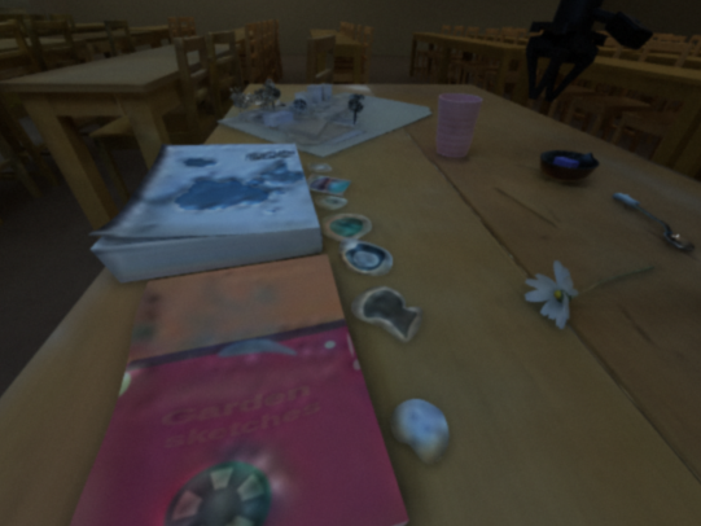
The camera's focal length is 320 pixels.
What's the 3D distance the white book seen at (246,214) to the dark grey sticker seen at (402,324)? [inches] Tell me briefly. Roughly 8.3 inches in a straight line.
Could you estimate how far the white book seen at (246,214) is from the camera? [inches] Tell me briefly. Close to 14.2 inches.
Depth of the pink plastic cup seen at (448,130) from the viewer? [inches] Tell me briefly. Estimated at 22.1 inches.
How far is the spot at (346,406) from where the picture was taken? [inches] Answer in a sentence. It's roughly 8.0 inches from the lens.
Find the distance between the dark grey sticker seen at (402,324) and the camera. [inches] Answer in a sentence. Its depth is about 10.9 inches.
Is it the case that the white flower seen at (560,303) is closer to the camera than the bowl seen at (546,169)? Return a boolean. true
